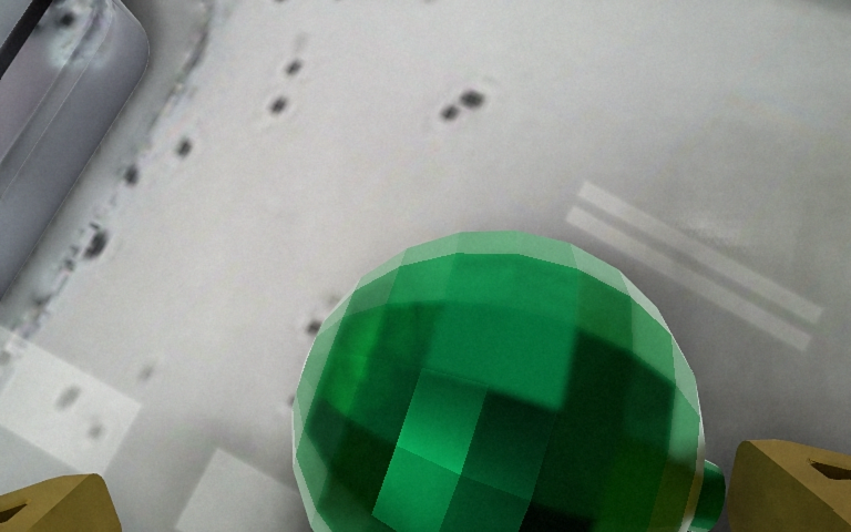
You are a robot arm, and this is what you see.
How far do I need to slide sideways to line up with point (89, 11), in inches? left 2.2
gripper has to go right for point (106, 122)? No.
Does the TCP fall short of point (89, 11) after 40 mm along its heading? Yes.
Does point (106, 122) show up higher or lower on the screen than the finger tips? Higher.
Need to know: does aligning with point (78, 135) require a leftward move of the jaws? Yes.
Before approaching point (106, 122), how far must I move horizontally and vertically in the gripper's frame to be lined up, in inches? left 2.3; up 1.2
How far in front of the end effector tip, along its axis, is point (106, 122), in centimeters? 6.0
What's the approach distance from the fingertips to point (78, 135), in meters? 0.054
